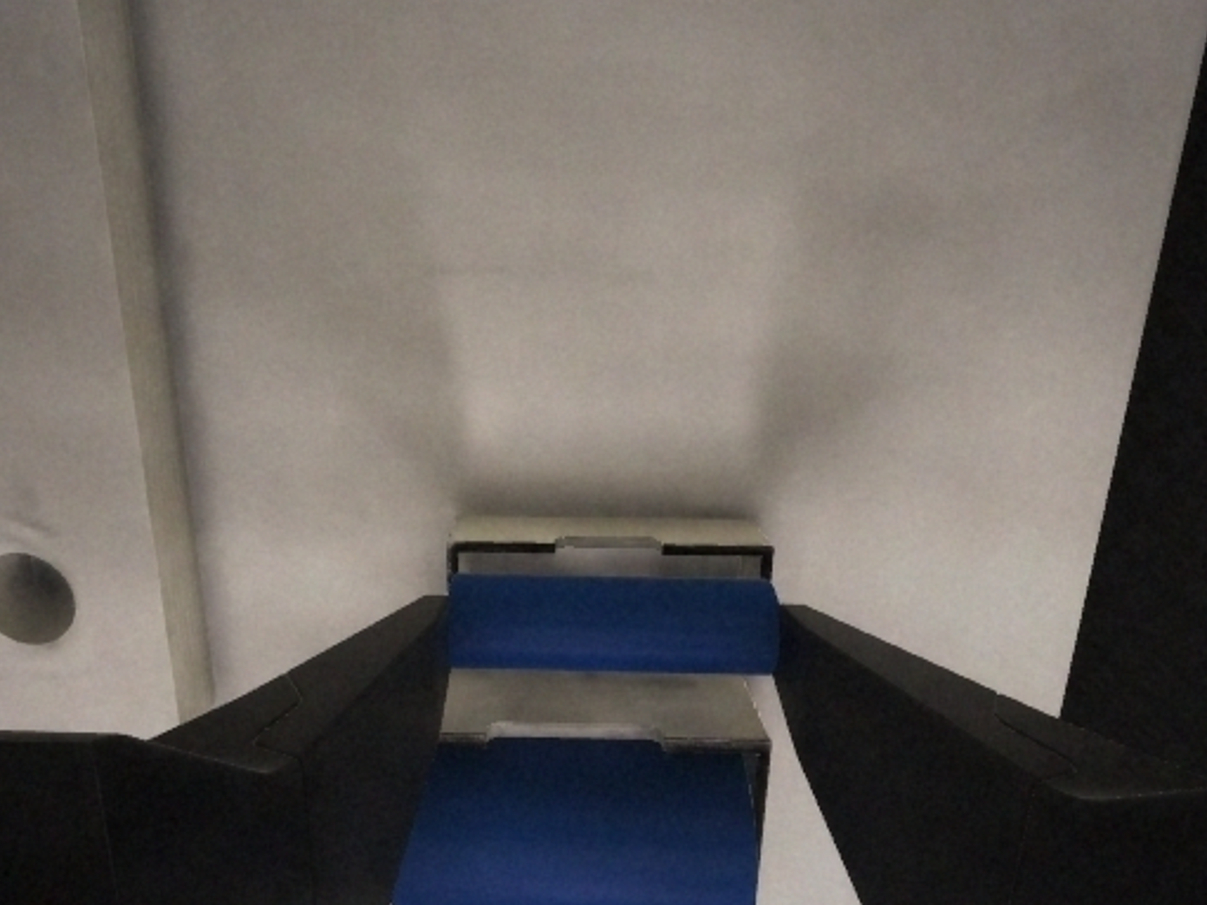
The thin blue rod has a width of 14mm.
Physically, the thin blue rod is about 48mm in length.
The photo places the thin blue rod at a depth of 105mm.
